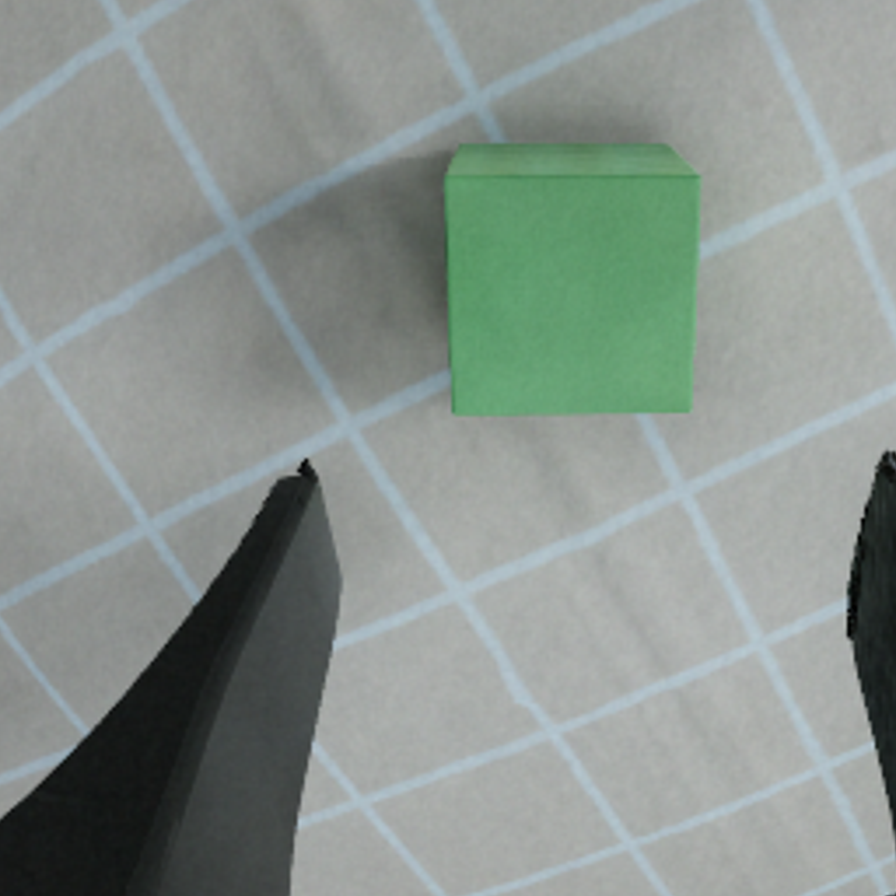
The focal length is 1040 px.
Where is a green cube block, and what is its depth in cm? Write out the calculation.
Location: (540, 229)
Edges: (448, 280), (696, 280)
Size in the image = 696 - 448 = 248 px
Physical size ~ 3.4 cm
Depth = focal length * physical size / size in the image = 1040 * 3.4 / 248 = 14.3 cm
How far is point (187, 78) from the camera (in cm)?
16.0
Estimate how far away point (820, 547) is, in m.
0.194
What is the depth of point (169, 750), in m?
0.080
